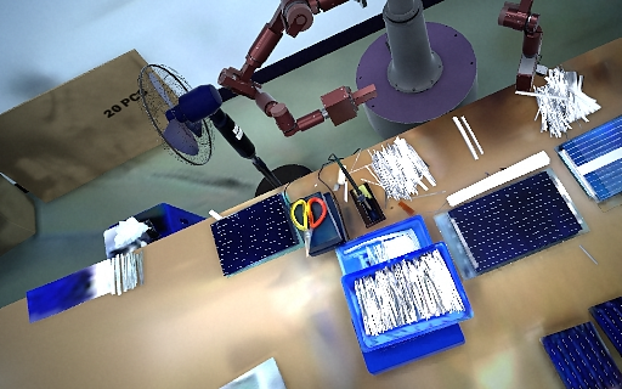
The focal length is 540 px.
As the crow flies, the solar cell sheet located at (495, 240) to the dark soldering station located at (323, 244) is 0.53 m.
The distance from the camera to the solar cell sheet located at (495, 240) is 1.63 m.
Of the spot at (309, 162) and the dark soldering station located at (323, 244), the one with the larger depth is the spot at (309, 162).
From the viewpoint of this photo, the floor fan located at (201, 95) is 1.89 m away.
